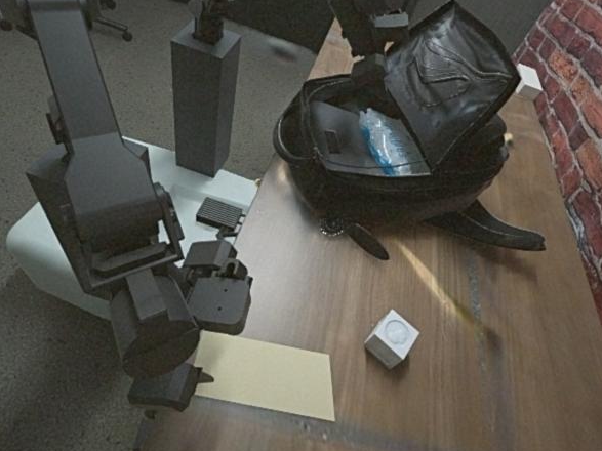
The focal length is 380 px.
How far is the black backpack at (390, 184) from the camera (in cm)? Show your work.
Physical span ≈ 40.6 cm
Opposite edges: (319, 225), (503, 121)
Span in pixels = sqrt((503 - 319)^2 + (225 - 121)^2) = 211 px
Depth = focal length * physical span / span in pixels = 380 * 40.6 / 211 = 73.1 cm
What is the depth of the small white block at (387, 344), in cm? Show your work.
Physical span ≈ 7.2 cm
Opposite edges: (377, 357), (407, 323)
Span in pixels = sqrt((407 - 377)^2 + (357 - 323)^2) = 45 px
Depth = focal length * physical span / span in pixels = 380 * 7.2 / 45 = 60.8 cm
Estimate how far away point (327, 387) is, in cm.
54.7
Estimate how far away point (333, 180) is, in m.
0.670
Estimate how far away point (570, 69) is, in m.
1.206
